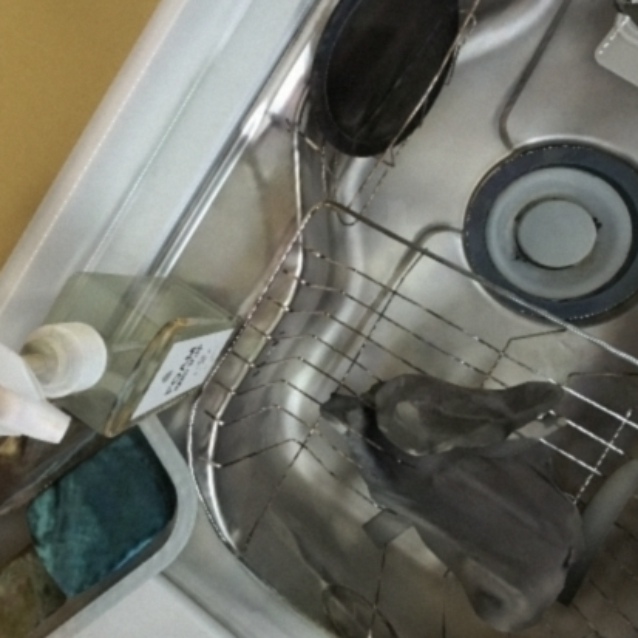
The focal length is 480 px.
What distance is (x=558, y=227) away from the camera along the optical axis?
53.4 centimetres

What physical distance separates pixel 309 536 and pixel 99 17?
453 mm

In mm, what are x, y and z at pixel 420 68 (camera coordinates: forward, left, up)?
(407, -89, 221)

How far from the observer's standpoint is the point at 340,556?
47.9 cm

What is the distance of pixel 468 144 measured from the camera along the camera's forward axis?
522mm

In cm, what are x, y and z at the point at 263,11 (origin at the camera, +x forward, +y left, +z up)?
(34.1, 4.3, 23.7)

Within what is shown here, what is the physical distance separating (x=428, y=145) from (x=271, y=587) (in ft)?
1.457

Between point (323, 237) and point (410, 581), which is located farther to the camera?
point (410, 581)

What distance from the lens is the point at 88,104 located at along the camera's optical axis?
288 mm

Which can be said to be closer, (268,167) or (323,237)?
(268,167)

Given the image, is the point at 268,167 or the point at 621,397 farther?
the point at 621,397

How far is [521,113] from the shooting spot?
1.675 feet

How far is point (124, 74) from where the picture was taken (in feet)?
0.964

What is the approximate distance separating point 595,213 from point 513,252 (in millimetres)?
92

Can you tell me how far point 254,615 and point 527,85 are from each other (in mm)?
554

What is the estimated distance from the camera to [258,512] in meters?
0.446

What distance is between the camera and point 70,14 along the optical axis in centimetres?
23.6
